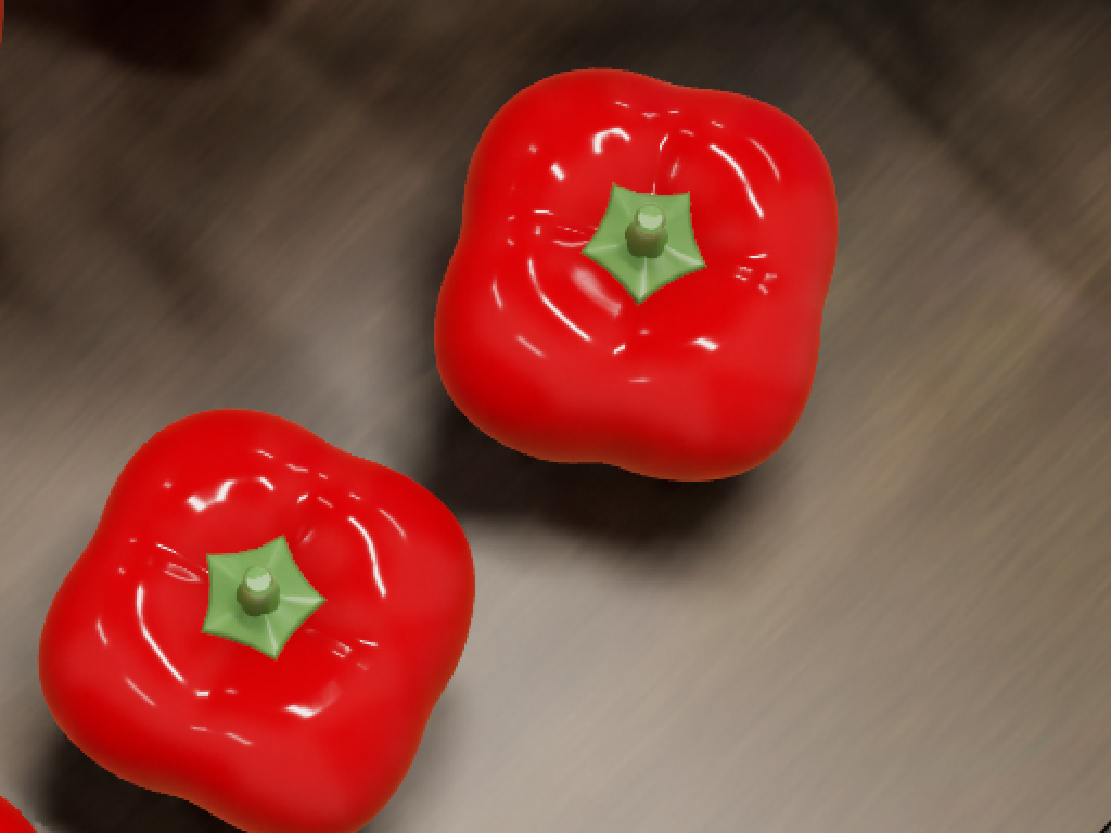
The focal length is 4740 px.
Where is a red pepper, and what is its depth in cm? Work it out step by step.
Pixel: (632, 211)
Opposite edges: (601, 461), (676, 84)
Span in the image = sqrt((676 - 601)^2 + (461 - 84)^2) = 384 px
True span ≈ 7.3 cm
Depth = focal length * true span / span in the image = 4740 * 7.3 / 384 = 90.1 cm
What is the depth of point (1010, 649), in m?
0.975
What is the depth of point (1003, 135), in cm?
99.7
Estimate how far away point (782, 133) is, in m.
0.903
